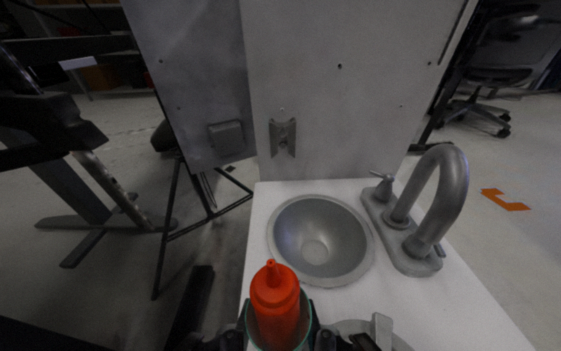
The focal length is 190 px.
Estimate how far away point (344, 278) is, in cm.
23.6
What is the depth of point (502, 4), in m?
0.810
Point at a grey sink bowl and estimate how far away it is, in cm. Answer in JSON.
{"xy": [302, 239], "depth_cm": 35.1}
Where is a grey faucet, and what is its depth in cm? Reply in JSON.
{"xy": [442, 219], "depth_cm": 16.1}
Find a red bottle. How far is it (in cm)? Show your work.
Position in the image: (282, 318)
Edge pixels: (252, 305), (299, 304)
Size in the image = √((299 − 252)² + (305 − 304)²) = 47 px
Physical size ≈ 3.2 cm
Distance from the camera = focal length × physical size ÷ size in the image = 190 × 3.2 ÷ 47 = 12.9 cm
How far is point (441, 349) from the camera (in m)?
0.186
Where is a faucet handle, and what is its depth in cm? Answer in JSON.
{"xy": [388, 178], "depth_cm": 29.7}
